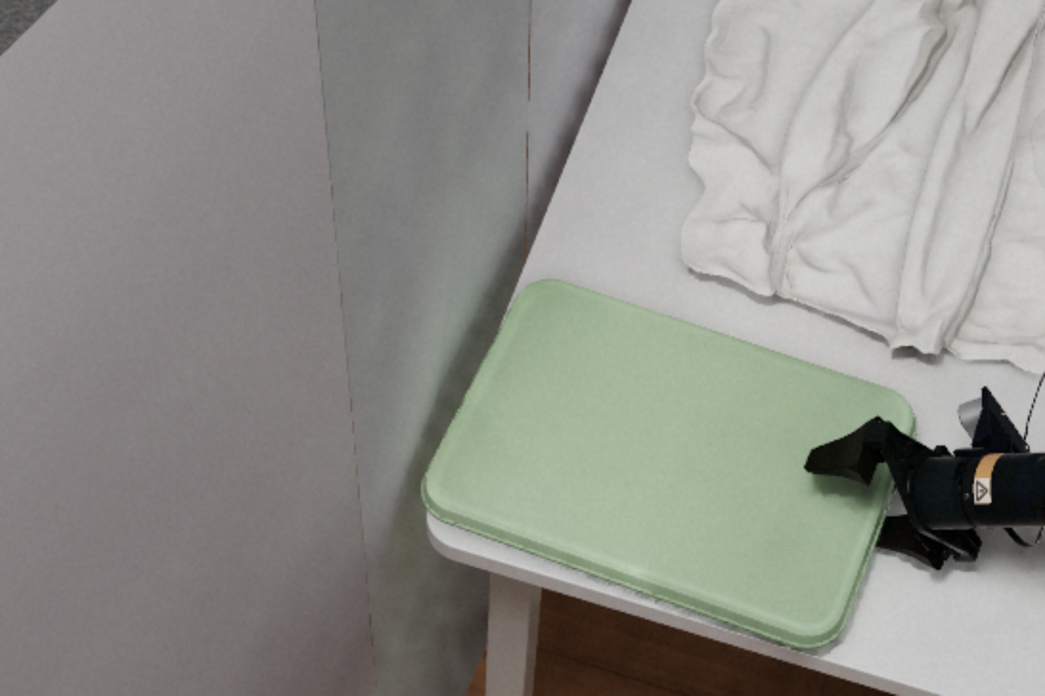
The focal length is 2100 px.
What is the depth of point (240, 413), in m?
1.301
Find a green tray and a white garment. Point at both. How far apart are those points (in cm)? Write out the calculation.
Green tray: pixel (569, 381), depth ≈ 179.3 cm
White garment: pixel (890, 174), depth ≈ 195.2 cm
Difference in the image plane ≈ 35.4 cm
Depth difference = 195.2 - 179.3 = 15.9 cm
Straight-line distance = sqrt(difference in the image plane^2 + depth difference^2) = sqrt(35.4^2 + 15.9^2) = 38.8 cm
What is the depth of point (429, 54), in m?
1.419
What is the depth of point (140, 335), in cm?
112.4
